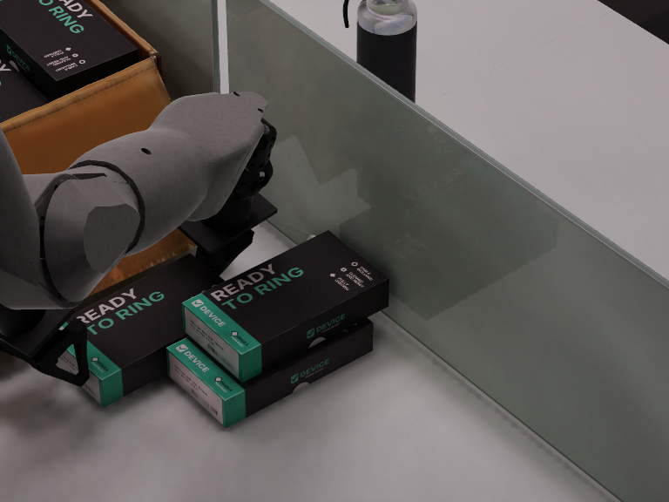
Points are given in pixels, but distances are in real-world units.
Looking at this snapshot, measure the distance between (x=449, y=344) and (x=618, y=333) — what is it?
0.293 m

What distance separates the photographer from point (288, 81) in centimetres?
258.4

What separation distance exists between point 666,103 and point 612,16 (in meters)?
0.196

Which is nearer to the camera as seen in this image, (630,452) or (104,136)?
(630,452)

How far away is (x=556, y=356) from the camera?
2.393 meters

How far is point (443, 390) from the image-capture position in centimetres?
255.3

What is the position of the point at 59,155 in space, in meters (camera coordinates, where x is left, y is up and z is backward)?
(0.296, 0.103, -2.603)

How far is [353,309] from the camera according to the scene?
255.6 centimetres

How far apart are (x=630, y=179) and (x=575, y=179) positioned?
0.211 ft

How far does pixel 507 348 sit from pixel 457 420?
0.357 ft

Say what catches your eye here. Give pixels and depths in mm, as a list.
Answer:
- box (238, 309): 2528 mm

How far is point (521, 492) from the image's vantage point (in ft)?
7.991

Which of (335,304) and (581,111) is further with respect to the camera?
(581,111)

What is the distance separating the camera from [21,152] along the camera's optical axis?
101.64 inches

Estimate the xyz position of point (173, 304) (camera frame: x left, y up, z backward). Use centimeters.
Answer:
(17.3, -5.8, -259.8)

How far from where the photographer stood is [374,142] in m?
2.498

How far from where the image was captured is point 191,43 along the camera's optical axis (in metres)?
2.720

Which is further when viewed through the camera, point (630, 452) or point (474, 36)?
point (474, 36)
